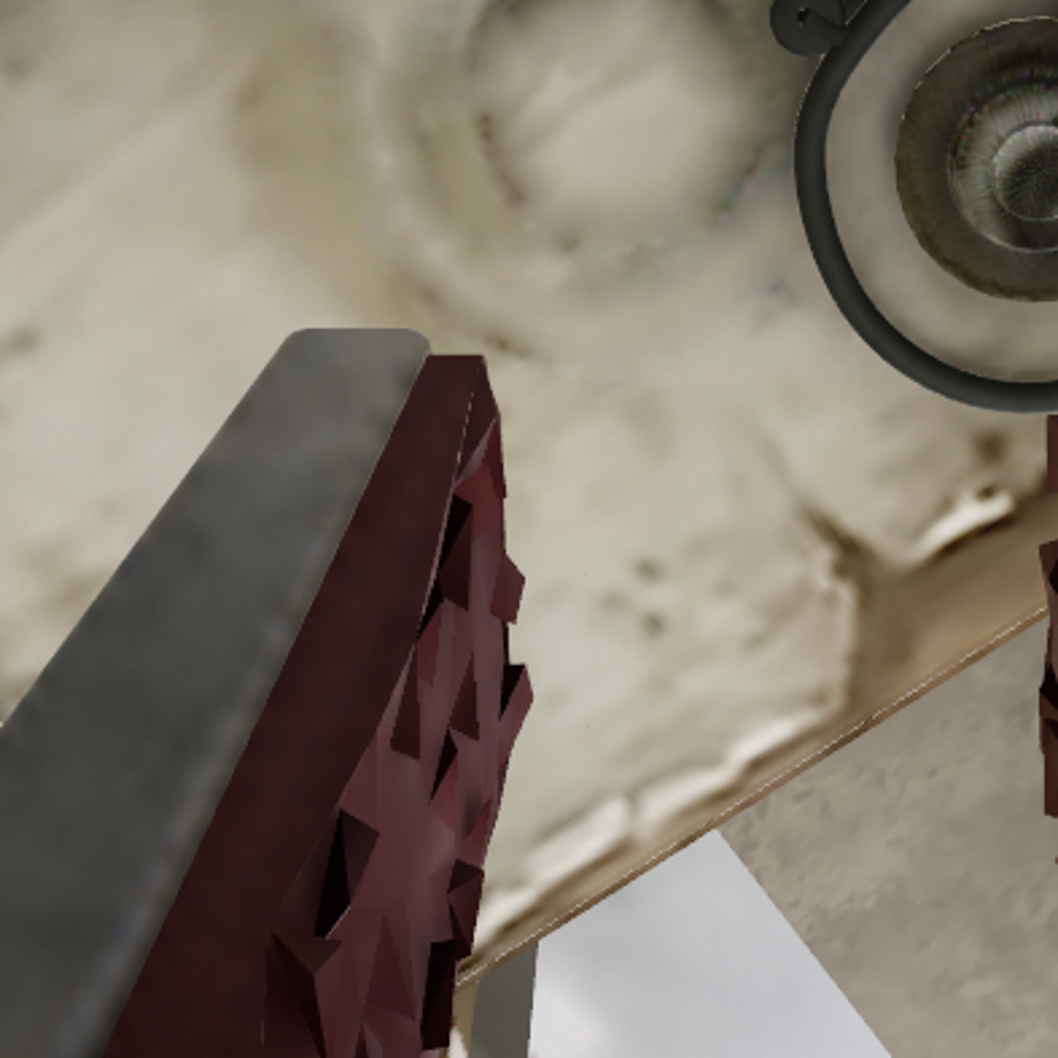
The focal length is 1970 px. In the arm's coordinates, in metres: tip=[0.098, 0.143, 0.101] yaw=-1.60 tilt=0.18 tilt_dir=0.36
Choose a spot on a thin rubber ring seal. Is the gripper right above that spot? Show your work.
Thin rubber ring seal: pixel (827, 79)
Where the gripper would land: (865, 221)
Error right in the picture: about -0.003 m
Error up in the picture: about 0.011 m
Picture right, in the arm's axes = (cos(yaw), sin(yaw)) = (cos(-1.60), sin(-1.60)) = (-0.029, -1.000)
Picture up, in the arm's axes = (-sin(yaw), cos(yaw)) = (1.000, -0.029)
Move = error right * picture right + error up * picture up = -0.003 * (-0.029, -1.000) + 0.011 * (1.000, -0.029) = (0.011, 0.003) m
Goal = tip + move = (0.098, 0.143) + (0.011, 0.003) = (0.109, 0.146) m
Length of the move = sqrt(0.011^2 + 0.003^2) = 0.011 m
Lined up (within 0.02 m)? 0.011 < 0.02, so yes
